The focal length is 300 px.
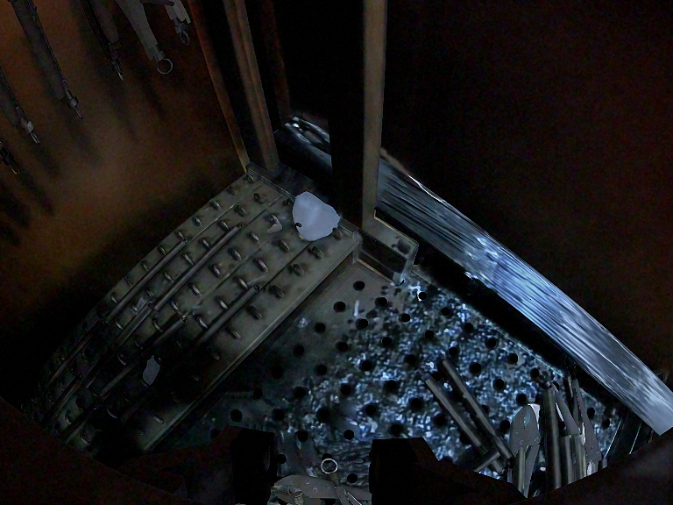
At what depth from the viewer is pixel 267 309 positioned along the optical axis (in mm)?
424

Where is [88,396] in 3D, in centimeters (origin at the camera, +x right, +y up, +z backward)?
(-42.7, -24.8, -34.0)

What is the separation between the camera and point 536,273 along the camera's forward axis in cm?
39.4

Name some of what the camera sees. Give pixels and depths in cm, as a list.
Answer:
- locking pliers (132, 8): 20.8 cm
- hanging pliers (30, 128): 19.3 cm
- small metal corner bracket (373, 245): 47.5 cm

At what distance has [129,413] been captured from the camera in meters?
0.324

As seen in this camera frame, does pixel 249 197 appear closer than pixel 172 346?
No

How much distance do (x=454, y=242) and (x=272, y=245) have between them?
292 mm

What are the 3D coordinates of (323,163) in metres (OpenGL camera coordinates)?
(-0.023, 0.162, -0.523)

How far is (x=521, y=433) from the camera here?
13.40 inches

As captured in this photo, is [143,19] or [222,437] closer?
[222,437]

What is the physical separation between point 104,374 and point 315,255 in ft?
1.365

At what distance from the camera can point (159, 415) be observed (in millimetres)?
336

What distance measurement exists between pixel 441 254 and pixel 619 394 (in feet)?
1.337

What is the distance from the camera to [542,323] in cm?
36.2

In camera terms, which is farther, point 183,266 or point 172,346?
point 183,266

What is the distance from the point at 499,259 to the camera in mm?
411

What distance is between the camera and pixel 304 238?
1.614 ft

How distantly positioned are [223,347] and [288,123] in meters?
0.475
